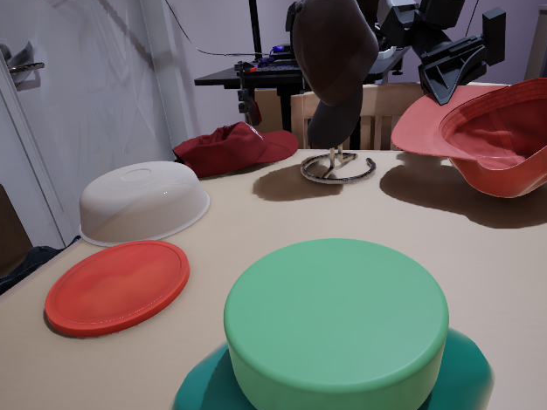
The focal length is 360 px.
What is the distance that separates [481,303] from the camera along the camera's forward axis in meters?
0.34

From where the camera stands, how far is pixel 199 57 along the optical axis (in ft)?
7.10

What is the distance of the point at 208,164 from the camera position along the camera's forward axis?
67.4 cm

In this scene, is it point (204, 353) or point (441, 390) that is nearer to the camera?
point (441, 390)

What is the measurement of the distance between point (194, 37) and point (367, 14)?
180.4 cm

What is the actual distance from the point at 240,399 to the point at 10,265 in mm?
1299

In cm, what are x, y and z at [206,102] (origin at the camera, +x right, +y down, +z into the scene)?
(-42.6, -65.4, 228.5)

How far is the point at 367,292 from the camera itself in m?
0.09

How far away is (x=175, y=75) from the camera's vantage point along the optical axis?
6.365 feet

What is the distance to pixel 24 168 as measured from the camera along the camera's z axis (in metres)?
1.23

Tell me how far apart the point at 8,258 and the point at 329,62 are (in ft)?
3.77

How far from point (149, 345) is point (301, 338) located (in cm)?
29.6

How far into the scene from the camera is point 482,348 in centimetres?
29.6

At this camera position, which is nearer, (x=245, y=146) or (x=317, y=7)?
(x=317, y=7)

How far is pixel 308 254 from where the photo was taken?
11.0 centimetres

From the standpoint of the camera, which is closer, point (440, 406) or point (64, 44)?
point (440, 406)

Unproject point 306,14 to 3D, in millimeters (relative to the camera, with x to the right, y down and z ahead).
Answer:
(45, -263, 494)
